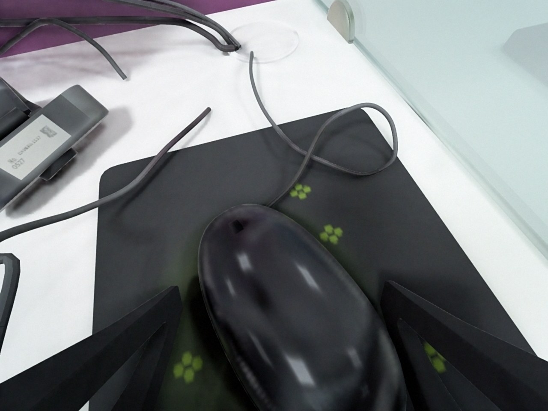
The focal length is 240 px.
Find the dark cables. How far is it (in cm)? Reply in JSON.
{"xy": [75, 19], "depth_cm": 19.0}
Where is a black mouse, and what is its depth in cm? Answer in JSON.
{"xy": [306, 352], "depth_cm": 7.5}
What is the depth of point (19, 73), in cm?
21.4
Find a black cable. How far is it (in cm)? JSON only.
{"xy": [43, 21], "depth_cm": 18.0}
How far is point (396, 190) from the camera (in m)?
0.14
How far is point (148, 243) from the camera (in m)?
0.13
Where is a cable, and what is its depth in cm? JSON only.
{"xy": [336, 116], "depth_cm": 13.3}
